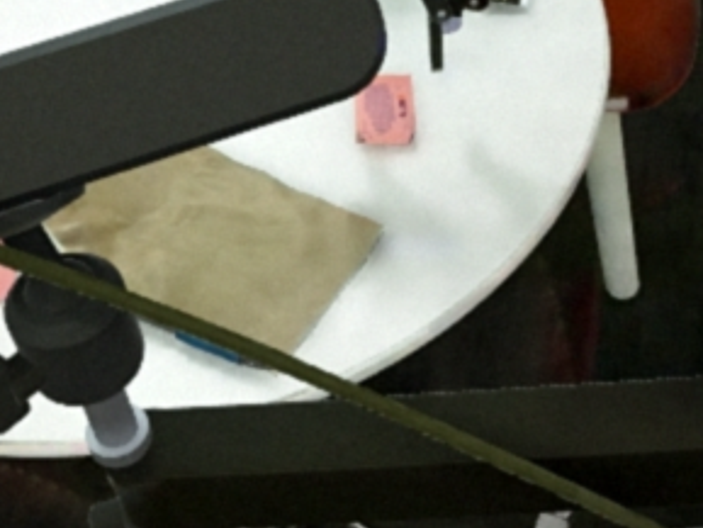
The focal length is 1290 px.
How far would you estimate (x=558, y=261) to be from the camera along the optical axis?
163.7 centimetres

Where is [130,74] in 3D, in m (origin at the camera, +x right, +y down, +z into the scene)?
(-0.044, -0.038, 0.258)

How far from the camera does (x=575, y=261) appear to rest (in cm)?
163.5

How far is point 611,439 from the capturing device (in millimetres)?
316

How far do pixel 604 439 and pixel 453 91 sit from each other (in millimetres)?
485

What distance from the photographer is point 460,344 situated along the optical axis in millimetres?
1571

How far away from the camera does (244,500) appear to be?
329mm

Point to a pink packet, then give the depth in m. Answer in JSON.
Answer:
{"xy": [390, 127], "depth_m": 0.755}

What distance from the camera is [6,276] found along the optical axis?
0.707 metres

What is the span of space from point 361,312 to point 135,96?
42.5 centimetres

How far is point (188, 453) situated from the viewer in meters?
0.325

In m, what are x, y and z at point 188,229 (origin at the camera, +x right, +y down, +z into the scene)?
(-0.090, -0.019, 0.717)

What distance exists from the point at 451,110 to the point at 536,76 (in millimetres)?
59

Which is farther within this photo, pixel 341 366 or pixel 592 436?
pixel 341 366

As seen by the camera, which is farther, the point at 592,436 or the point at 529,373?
the point at 529,373

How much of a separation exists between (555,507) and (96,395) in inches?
4.77

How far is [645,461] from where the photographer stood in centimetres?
31.6
